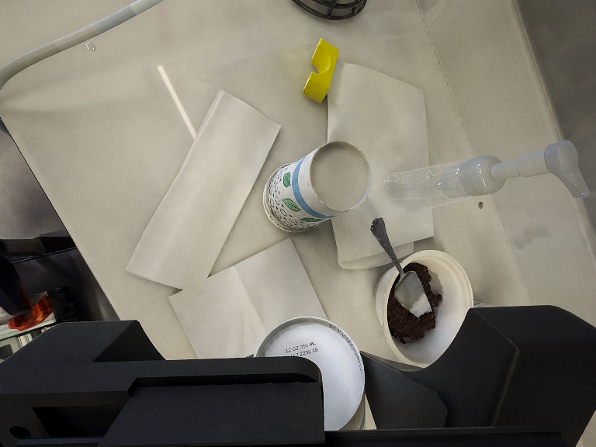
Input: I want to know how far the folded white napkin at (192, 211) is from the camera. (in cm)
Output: Around 25.7 centimeters.
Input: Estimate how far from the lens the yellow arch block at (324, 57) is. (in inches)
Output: Somewhere near 11.9 inches.
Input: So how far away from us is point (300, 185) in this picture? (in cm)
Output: Estimated at 19.1 centimeters.
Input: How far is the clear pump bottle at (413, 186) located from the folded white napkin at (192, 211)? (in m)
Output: Close to 0.280 meters.
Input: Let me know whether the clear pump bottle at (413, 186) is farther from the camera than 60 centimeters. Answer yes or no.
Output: No
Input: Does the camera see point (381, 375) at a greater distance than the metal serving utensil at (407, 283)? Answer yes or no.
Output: No
